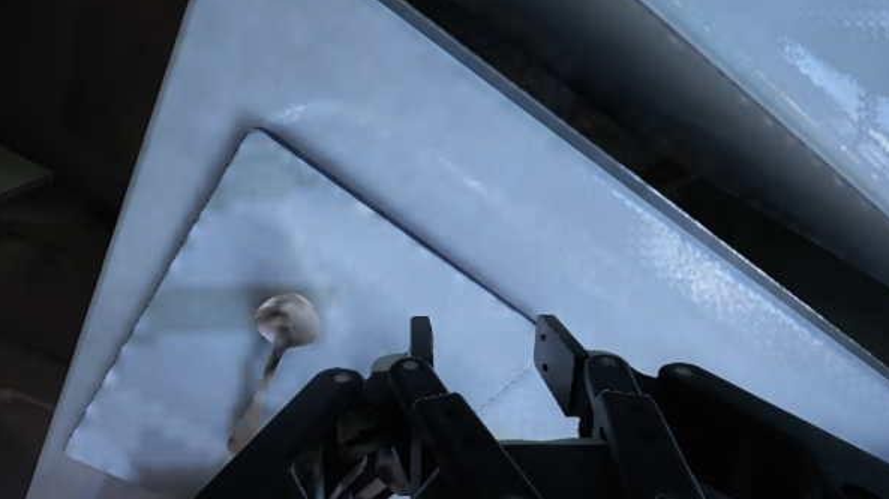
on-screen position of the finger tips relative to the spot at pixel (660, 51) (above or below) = below
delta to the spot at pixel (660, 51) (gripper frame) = right: 0.111 m, up: 0.122 m, forward: 0.092 m
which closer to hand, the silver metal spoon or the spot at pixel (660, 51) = the silver metal spoon
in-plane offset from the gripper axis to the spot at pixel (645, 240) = right: 0.093 m, up: 0.026 m
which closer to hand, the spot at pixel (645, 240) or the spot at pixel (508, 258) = the spot at pixel (508, 258)
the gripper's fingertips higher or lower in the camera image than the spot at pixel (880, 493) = higher
